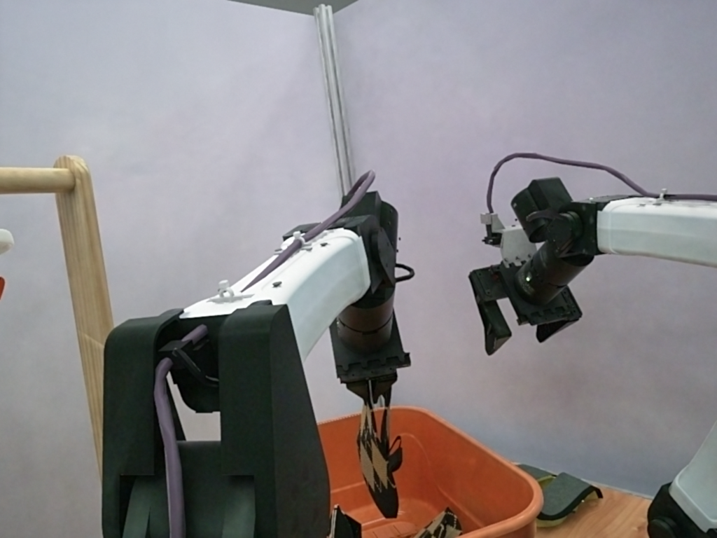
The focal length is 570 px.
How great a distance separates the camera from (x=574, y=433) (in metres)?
1.01

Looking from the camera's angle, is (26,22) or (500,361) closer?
(26,22)

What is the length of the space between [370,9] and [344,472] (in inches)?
35.64

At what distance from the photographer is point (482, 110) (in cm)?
103.6

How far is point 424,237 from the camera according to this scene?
118.4cm

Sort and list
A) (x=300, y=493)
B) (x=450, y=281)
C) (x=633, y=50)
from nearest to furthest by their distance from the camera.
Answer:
(x=300, y=493) < (x=633, y=50) < (x=450, y=281)

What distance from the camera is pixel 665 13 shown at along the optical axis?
0.80m

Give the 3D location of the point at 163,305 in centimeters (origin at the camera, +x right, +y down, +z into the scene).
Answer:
(-34.3, 6.5, 100.9)

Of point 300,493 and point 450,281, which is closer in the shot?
point 300,493

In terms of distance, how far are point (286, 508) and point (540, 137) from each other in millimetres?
854

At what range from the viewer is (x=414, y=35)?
111.8cm

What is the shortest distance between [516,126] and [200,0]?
24.81 inches

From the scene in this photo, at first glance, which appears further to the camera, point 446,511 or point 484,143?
point 484,143

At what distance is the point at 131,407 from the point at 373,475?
455mm

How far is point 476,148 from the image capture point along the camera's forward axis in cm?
105.8

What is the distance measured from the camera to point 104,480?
0.27m

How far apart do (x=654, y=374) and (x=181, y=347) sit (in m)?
0.83

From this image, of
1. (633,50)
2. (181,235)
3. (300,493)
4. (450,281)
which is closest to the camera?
(300,493)

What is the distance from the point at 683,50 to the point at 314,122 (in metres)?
0.71

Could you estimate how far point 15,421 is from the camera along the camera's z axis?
84.9cm

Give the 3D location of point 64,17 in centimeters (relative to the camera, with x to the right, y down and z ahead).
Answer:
(-46.8, -39.9, 91.0)

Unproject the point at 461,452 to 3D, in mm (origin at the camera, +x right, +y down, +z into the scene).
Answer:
(135, 240, 752)

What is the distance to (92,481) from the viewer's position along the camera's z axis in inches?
36.22
